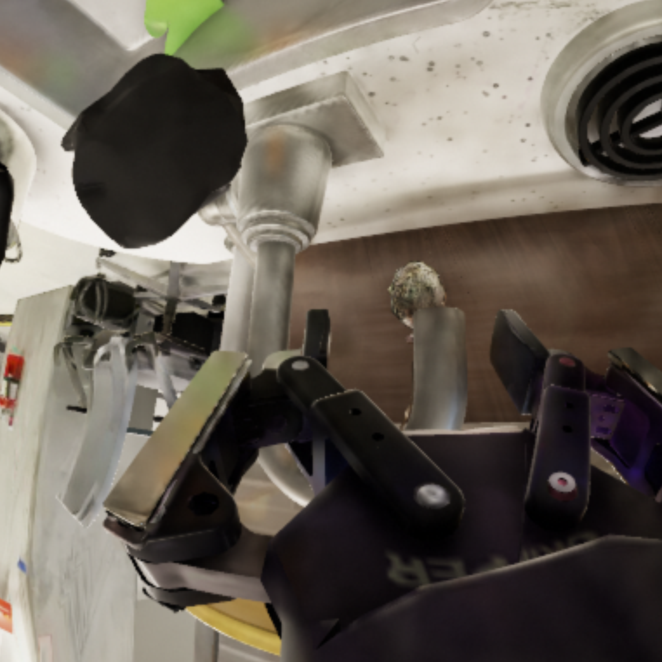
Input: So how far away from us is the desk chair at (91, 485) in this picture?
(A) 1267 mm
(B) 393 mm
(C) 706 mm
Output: (A) 1267 mm
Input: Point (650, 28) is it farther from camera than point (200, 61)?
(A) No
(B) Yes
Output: (A) No
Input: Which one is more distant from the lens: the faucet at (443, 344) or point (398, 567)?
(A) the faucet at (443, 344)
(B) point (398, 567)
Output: (A) the faucet at (443, 344)
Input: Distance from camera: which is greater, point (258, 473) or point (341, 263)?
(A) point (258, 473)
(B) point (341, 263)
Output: (B) point (341, 263)
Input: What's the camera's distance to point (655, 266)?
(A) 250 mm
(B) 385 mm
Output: (A) 250 mm
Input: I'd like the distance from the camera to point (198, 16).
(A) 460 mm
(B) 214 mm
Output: (B) 214 mm
